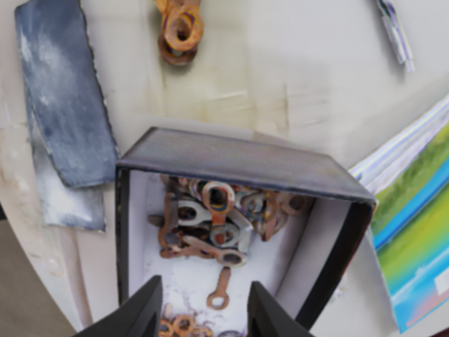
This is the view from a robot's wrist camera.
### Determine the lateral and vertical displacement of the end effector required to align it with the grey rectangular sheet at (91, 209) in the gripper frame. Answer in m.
0.090 m to the left / 0.014 m down

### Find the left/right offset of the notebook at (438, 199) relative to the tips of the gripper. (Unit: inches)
7.3 in to the right

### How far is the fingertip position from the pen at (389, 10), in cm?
About 19.4 cm

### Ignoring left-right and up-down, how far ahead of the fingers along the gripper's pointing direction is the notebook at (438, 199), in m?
About 0.073 m

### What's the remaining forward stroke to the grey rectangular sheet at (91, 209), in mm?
About 87 mm

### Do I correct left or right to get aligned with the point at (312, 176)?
Right

